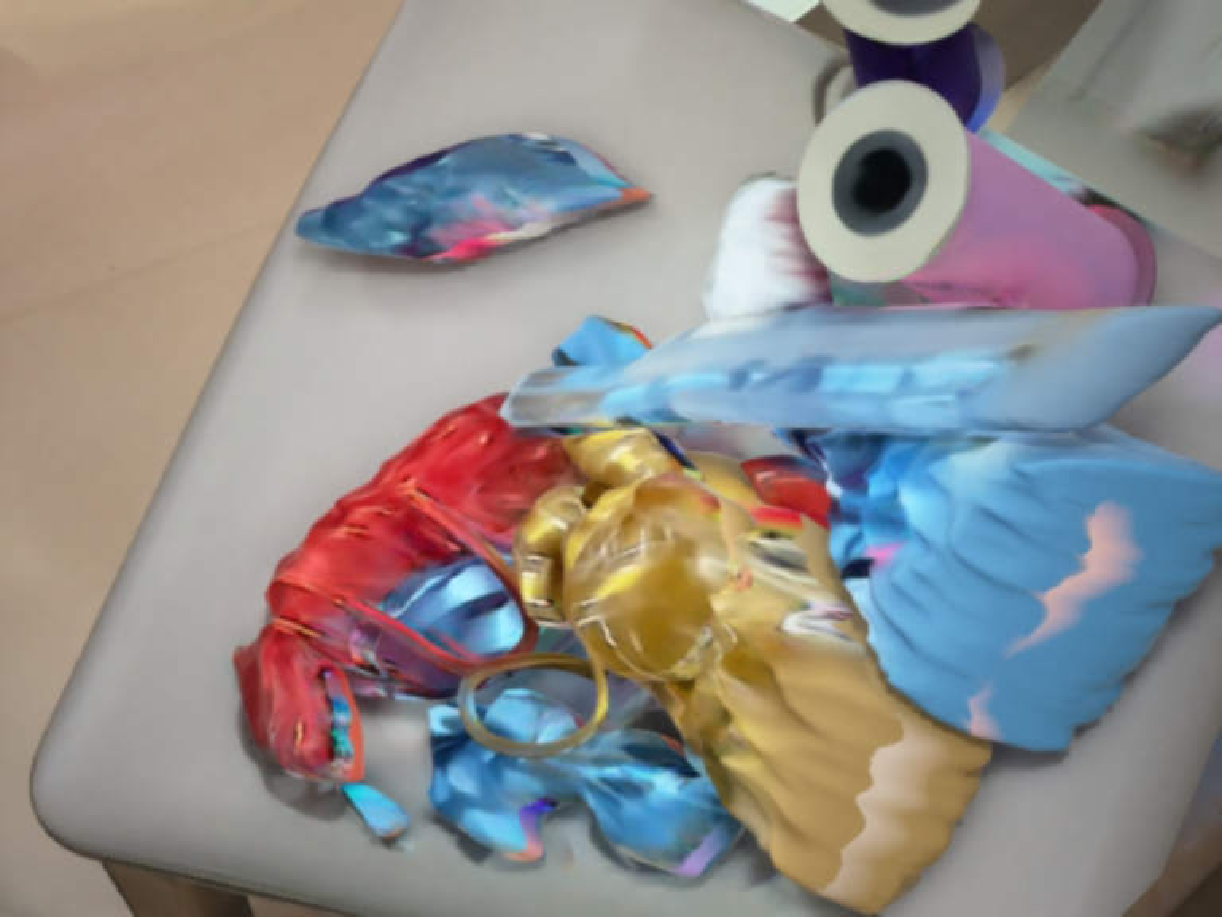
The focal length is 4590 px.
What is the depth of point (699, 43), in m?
1.832
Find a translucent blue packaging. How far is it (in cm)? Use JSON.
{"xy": [879, 379], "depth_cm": 166.2}
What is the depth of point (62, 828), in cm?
174.7
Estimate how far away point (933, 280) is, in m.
1.684
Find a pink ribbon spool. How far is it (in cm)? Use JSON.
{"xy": [966, 217], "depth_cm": 166.2}
